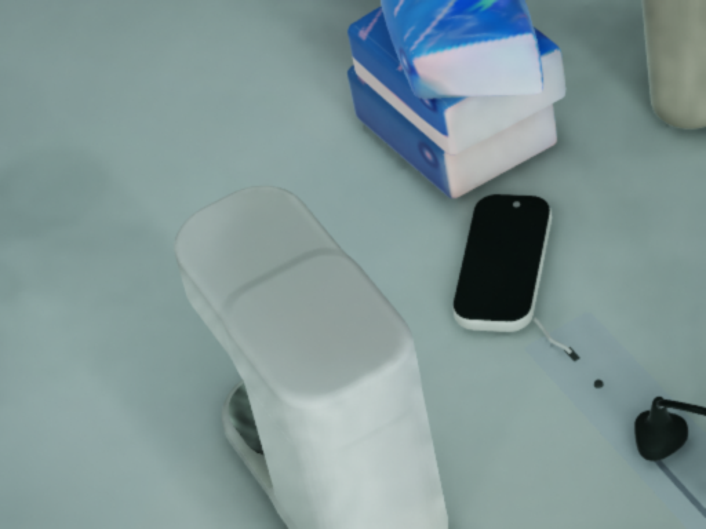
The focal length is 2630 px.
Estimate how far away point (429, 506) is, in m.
1.760
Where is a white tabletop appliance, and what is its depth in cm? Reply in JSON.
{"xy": [266, 295], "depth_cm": 170.1}
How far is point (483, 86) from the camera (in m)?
1.925
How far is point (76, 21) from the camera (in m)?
2.226
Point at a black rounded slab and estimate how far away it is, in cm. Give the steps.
Location: (508, 247)
Edge pixels: (463, 254), (541, 270)
Apparent size = √((541 - 463)² + (270 - 254)²) = 80 px
Actual size ≈ 6.1 cm
Depth = focal length · actual size / apparent size = 2630 · 6.1 / 80 = 200.5 cm
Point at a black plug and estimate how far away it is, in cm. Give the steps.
Location: (669, 431)
Edge pixels: (639, 414), (676, 451)
Apparent size = √((676 - 639)² + (451 - 414)²) = 52 px
Actual size ≈ 3.7 cm
Depth = focal length · actual size / apparent size = 2630 · 3.7 / 52 = 187.1 cm
